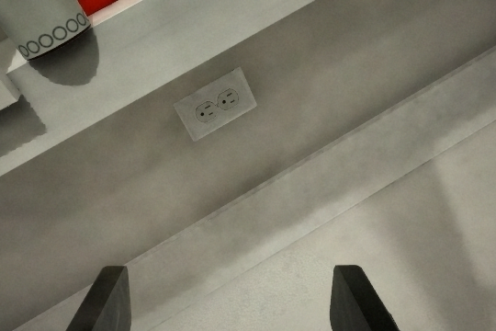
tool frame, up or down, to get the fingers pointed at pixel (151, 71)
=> up
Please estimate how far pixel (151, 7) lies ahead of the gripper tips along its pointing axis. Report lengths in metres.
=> about 0.181 m
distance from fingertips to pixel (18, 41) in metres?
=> about 0.208 m
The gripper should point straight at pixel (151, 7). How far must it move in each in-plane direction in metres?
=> 0.054 m to the left, 0.097 m up
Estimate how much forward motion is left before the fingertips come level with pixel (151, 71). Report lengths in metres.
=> about 0.187 m
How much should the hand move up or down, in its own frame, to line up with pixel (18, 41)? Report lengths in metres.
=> 0.075 m up
